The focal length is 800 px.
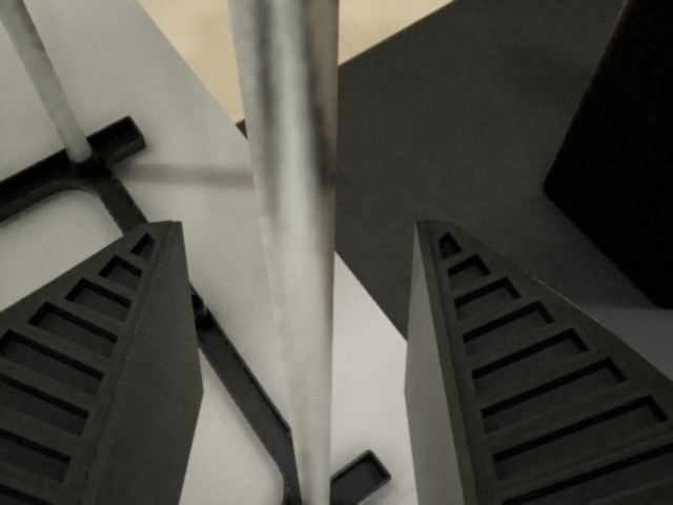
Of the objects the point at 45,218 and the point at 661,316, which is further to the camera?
the point at 661,316

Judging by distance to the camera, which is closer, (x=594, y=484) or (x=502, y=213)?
(x=594, y=484)

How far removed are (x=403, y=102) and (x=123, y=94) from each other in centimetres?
40.8

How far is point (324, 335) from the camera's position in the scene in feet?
0.394

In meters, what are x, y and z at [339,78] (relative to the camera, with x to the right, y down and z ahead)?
(0.002, -0.161, 0.737)

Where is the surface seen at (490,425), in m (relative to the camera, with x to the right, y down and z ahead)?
(0.013, 0.015, 0.068)

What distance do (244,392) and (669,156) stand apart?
368mm

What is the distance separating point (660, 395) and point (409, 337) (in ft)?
0.116

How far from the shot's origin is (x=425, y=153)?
70.0 cm

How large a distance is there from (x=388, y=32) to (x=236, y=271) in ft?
3.092

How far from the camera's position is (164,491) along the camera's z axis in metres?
0.084

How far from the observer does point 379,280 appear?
643mm

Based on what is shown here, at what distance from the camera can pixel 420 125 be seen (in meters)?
0.713

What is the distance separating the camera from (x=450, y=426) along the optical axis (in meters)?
0.067

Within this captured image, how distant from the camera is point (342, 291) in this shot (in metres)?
0.311

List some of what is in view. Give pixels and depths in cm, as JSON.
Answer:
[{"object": "silver metal rod", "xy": [292, 67], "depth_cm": 6.5}]

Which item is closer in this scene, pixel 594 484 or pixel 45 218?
pixel 594 484

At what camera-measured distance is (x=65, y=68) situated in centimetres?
36.0
